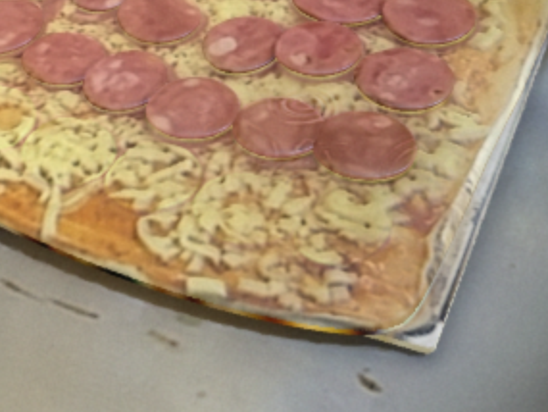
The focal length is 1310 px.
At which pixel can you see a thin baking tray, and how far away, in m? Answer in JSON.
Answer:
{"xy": [427, 316], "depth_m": 0.443}

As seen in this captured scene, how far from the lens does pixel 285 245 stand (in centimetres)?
45.6

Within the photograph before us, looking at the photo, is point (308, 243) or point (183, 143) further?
point (183, 143)

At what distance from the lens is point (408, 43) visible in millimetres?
533

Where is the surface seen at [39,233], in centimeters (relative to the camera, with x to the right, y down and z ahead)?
(-8.4, 1.0, 46.6)

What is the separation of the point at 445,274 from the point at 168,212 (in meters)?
0.099

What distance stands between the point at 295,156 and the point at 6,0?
0.509ft

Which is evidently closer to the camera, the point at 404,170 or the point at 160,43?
the point at 404,170

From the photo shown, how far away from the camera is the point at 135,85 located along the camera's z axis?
510 mm

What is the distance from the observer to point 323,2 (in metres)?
0.545

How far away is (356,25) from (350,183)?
0.093m

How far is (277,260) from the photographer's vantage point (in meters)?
0.452

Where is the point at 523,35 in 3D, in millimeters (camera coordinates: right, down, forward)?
(102, -70, 539)

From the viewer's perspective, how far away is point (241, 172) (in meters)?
0.481

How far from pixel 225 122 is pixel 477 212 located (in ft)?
0.324

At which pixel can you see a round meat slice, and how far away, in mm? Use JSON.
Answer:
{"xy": [220, 110], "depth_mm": 499}

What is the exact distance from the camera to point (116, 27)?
543 mm

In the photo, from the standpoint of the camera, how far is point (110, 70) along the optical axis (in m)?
0.517

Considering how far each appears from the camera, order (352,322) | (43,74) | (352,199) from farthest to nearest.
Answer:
(43,74)
(352,199)
(352,322)
